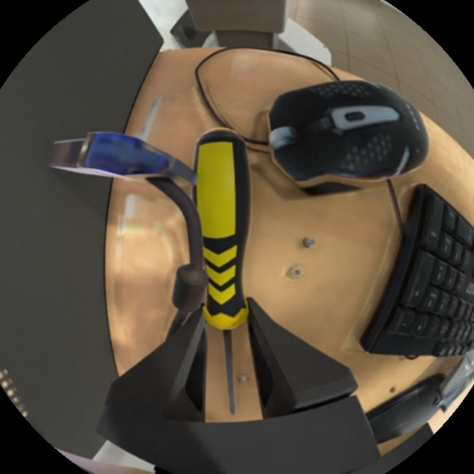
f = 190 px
To aim at the black mouse cord seen at (x=210, y=109), where should the TCP go, across and up or down?

0.3 in left; 4.5 in up

What's the remaining forward stroke to the black mouse cord seen at (x=210, y=109)?

approx. 1.4 in

